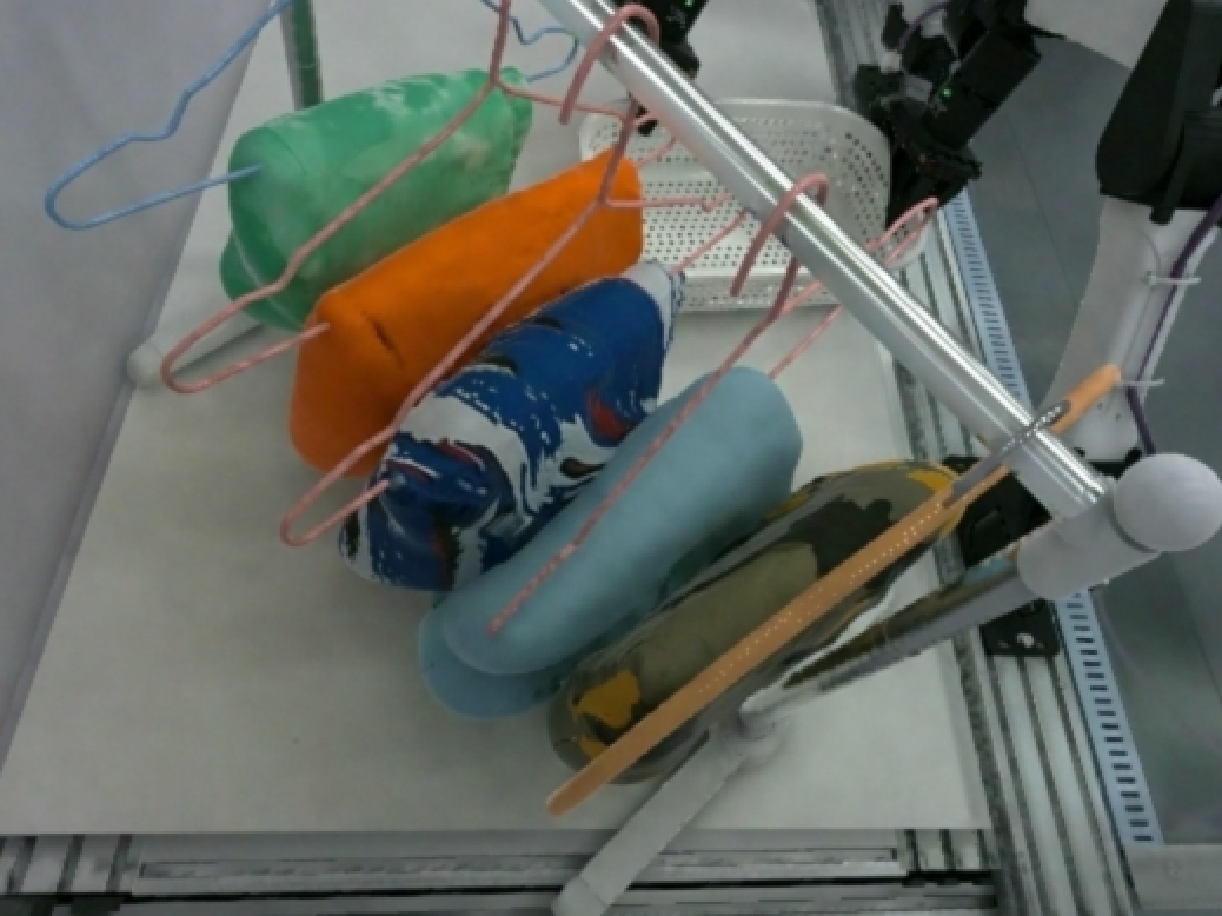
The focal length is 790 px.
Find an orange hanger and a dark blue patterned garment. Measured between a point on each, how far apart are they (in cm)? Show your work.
Orange hanger: pixel (738, 658), depth ≈ 32.6 cm
Dark blue patterned garment: pixel (559, 425), depth ≈ 46.5 cm
Gap in the image plane ≈ 13.3 cm
Depth gap = 46.5 - 32.6 = 13.9 cm
Total distance = √(gap in the image plane² + depth gap²) = √(13.3² + 13.9²) = 19.2 cm
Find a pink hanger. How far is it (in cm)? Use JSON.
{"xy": [519, 288], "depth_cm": 38.1}
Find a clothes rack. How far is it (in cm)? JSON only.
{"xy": [1152, 521], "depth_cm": 23.0}
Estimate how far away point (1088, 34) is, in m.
0.614
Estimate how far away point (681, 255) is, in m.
0.856
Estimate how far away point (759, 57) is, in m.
1.074
